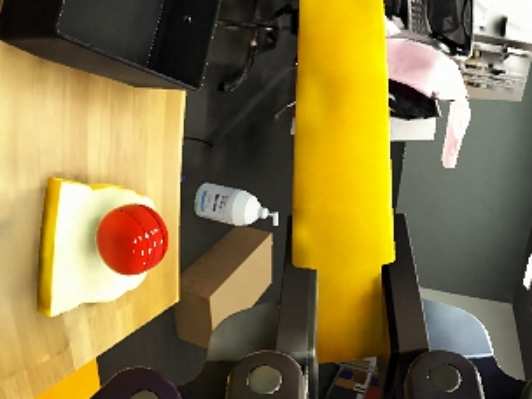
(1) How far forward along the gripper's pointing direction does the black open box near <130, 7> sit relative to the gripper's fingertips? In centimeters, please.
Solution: The black open box near <130, 7> is 28 centimeters ahead.
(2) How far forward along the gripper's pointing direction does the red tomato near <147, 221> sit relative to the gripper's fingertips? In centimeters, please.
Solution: The red tomato near <147, 221> is 17 centimeters ahead.
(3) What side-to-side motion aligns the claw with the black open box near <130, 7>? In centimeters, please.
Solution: For the black open box near <130, 7>: 17 centimeters to the left.
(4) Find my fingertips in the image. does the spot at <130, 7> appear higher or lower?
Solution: In the image, the spot at <130, 7> appears higher than the fingertips.
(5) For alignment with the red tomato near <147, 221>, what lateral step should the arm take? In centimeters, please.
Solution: Close to 14 centimeters to the left.
